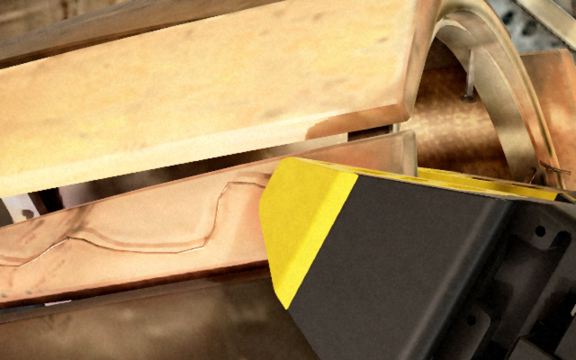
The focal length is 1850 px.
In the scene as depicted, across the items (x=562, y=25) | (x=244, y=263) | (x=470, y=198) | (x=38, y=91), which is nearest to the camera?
(x=470, y=198)

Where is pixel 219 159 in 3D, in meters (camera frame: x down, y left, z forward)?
(-0.007, 0.023, 0.612)

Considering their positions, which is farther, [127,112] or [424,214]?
[127,112]

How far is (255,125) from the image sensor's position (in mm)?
464

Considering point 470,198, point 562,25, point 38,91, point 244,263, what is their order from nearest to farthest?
point 470,198
point 244,263
point 38,91
point 562,25

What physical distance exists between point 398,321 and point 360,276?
0.53 inches

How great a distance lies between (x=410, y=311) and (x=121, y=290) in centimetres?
10.5

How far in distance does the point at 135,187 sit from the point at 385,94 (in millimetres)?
199

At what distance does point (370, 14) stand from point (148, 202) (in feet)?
0.25

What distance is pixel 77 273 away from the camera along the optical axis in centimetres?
48.6

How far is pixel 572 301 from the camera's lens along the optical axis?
1.381 feet

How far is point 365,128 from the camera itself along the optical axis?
45.4 centimetres

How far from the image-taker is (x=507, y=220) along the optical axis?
1.338ft

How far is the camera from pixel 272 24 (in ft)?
1.58

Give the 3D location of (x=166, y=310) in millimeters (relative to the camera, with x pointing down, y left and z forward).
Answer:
(33, 31, 468)

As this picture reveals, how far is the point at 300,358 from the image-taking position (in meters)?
0.45

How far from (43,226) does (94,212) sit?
0.055 ft

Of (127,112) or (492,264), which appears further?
(127,112)

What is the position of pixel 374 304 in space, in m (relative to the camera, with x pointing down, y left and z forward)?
(0.028, -0.019, 0.415)

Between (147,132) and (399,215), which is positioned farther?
(147,132)

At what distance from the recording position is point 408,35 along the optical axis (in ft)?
1.49

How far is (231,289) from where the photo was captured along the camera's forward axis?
458 mm

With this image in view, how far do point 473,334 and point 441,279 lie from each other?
14mm
